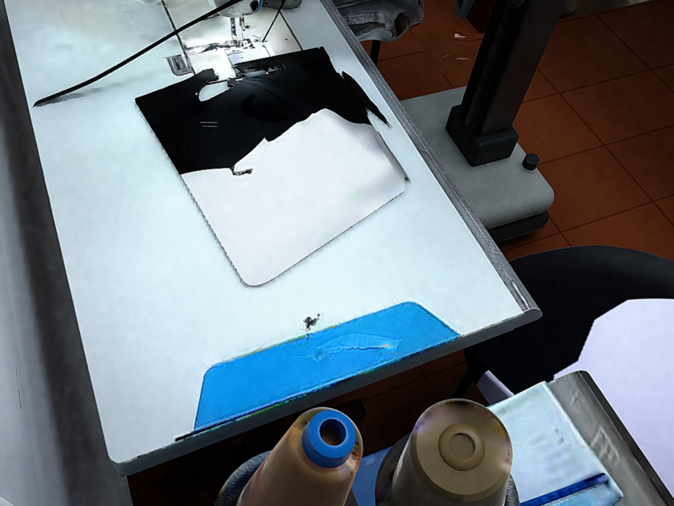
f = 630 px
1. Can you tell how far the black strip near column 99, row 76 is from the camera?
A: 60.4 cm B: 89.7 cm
B
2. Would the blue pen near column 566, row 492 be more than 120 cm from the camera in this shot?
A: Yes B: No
B
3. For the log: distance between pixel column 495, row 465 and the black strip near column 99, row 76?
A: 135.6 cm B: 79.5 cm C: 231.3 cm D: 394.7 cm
B
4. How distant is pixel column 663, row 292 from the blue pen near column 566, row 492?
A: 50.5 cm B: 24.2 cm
A
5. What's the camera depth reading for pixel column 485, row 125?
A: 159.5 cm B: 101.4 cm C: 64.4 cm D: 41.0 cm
A
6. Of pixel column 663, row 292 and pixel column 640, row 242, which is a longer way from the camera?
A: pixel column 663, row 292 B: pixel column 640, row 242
B
